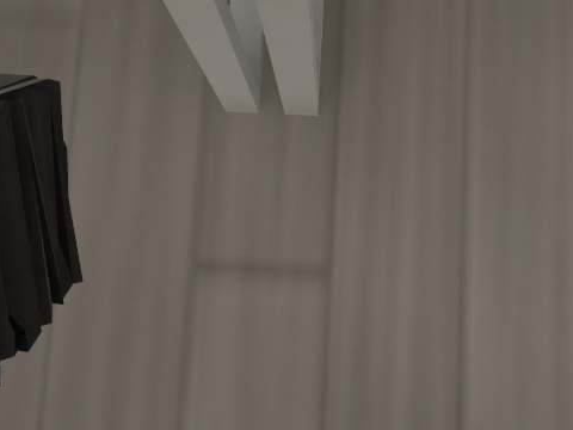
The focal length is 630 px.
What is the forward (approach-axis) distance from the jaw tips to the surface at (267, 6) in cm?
43.2 cm
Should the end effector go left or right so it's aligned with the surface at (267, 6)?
left
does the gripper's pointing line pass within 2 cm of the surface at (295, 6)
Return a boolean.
false
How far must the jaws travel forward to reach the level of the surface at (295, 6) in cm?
43.0 cm
